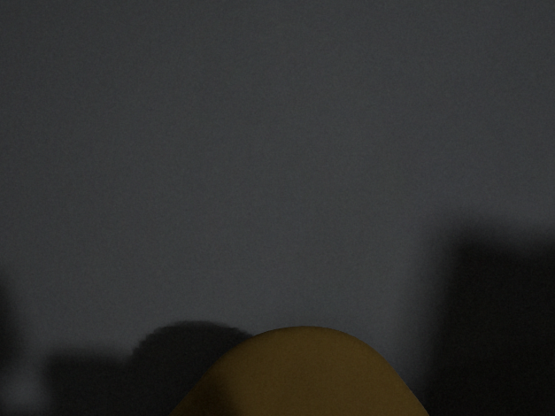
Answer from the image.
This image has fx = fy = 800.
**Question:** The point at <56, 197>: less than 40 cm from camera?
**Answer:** yep

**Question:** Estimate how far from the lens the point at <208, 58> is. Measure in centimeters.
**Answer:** Estimated at 26.4 cm.

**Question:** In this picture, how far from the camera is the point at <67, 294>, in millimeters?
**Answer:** Depth: 232 mm.

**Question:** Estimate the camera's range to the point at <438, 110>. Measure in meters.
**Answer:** Approximately 0.254 m.

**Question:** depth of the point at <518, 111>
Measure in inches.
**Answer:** Approximately 10.0 in.

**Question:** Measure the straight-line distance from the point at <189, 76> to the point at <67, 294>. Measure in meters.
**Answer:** Just about 0.080 m.

